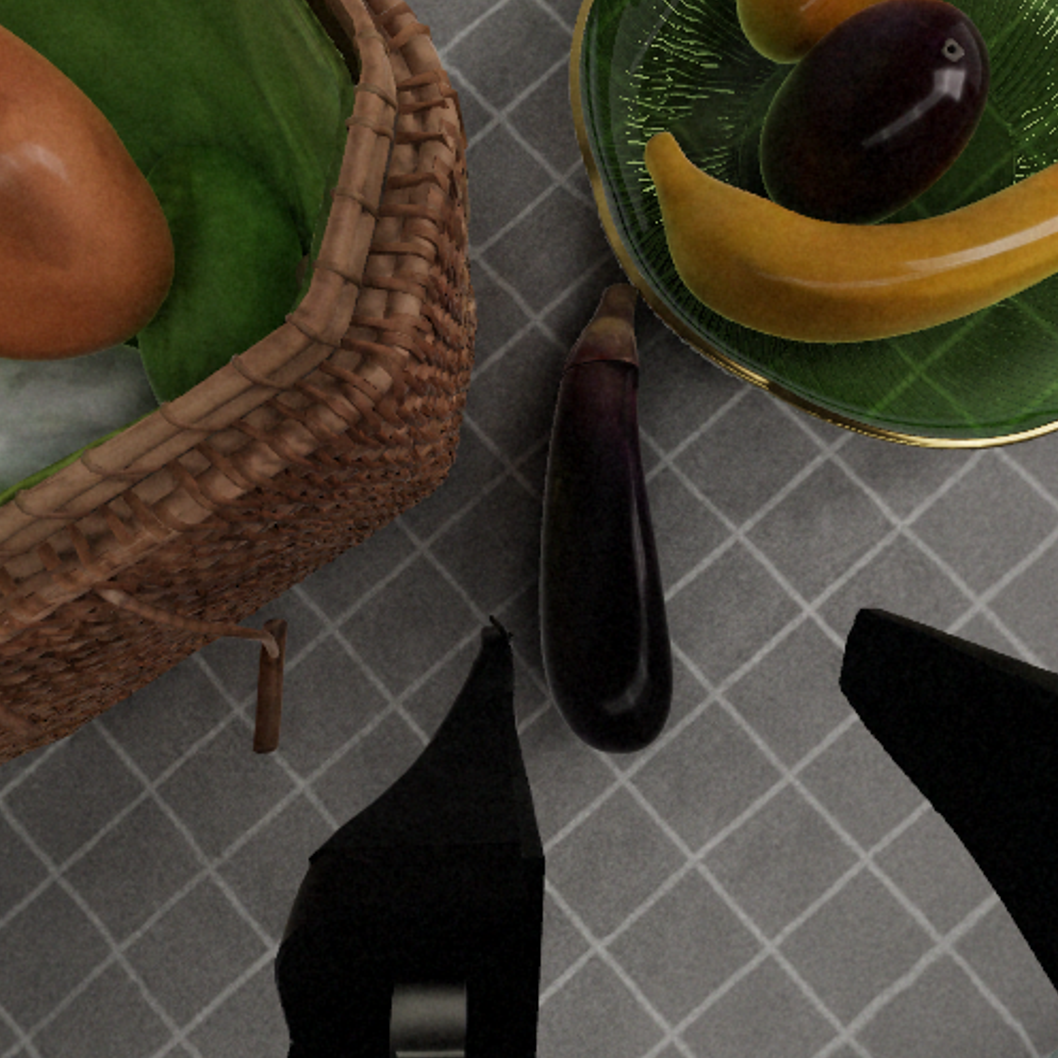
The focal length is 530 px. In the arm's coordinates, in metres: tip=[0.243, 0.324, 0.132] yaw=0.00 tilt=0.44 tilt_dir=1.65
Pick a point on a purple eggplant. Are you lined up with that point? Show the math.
Purple eggplant: at (624, 612)
Where the gripper would land: (632, 627)
Gap right in the picture: about -0.003 m
Gap up in the picture: about 0.005 m
Picture right, in the arm's axes = (cos(yaw), sin(yaw)) = (cos(0.00), sin(0.00)) = (1.000, 0.000)
Picture up, in the arm's axes = (-sin(yaw), cos(yaw)) = (0.000, 1.000)
Move = gap right * picture right + gap up * picture up = -0.003 * (1.000, 0.000) + 0.005 * (0.000, 1.000) = (-0.003, 0.005) m
Goal = tip + move = (0.243, 0.324) + (-0.003, 0.005) = (0.240, 0.329) m
Length of the move = sqrt((-0.003)^2 + 0.005^2) = 0.006 m
Lined up (within 0.02 m)? 0.006 < 0.02, so yes
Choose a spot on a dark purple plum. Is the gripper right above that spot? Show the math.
Dark purple plum: at (846, 113)
Where the gripper would land: (632, 627)
Gap right in the picture: about 0.073 m
Gap up in the picture: about 0.154 m
Picture right, in the arm's axes = (cos(yaw), sin(yaw)) = (cos(0.00), sin(0.00)) = (1.000, 0.000)
Picture up, in the arm's axes = (-sin(yaw), cos(yaw)) = (0.000, 1.000)
Move = gap right * picture right + gap up * picture up = 0.073 * (1.000, 0.000) + 0.154 * (0.000, 1.000) = (0.073, 0.154) m
Goal = tip + move = (0.243, 0.324) + (0.073, 0.154) = (0.316, 0.478) m
Length of the move = sqrt(0.073^2 + 0.154^2) = 0.170 m
Lined up (within 0.02 m)? 0.170 >= 0.02, so no
